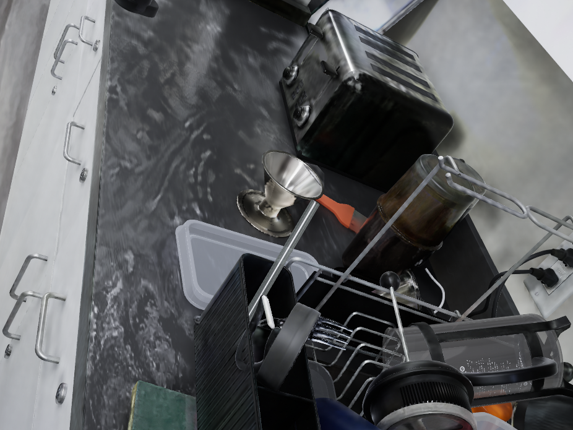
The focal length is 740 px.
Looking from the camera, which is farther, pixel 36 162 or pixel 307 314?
pixel 36 162

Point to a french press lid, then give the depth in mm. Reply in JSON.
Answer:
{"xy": [434, 415], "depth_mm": 648}

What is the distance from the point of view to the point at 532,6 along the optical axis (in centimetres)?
77.0

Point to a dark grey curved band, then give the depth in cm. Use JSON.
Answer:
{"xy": [277, 350], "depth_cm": 61.2}

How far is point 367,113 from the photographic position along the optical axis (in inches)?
49.98

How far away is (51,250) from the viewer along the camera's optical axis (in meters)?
1.169

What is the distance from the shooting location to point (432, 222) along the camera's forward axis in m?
1.038

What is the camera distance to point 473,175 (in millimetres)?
1195

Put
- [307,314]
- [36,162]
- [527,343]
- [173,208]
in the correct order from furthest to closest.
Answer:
1. [36,162]
2. [173,208]
3. [527,343]
4. [307,314]

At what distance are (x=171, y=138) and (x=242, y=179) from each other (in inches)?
5.01

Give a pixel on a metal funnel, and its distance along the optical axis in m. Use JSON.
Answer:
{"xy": [262, 211], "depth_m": 1.107}

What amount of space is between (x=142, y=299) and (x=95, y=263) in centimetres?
6.8

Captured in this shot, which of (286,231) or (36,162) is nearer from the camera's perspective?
(286,231)

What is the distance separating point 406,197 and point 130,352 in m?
0.454

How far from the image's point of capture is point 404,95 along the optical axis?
1.265m

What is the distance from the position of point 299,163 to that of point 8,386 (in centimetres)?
55.8

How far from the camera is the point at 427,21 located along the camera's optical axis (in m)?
1.573

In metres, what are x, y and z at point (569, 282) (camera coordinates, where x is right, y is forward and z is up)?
(0.390, 1.025, -0.093)

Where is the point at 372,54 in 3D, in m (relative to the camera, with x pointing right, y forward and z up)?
(0.156, 1.337, 0.291)

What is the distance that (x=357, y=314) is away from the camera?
0.845 m

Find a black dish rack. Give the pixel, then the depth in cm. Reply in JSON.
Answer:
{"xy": [372, 312], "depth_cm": 84.6}

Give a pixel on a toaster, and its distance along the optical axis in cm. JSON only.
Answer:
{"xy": [385, 102], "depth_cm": 125.9}
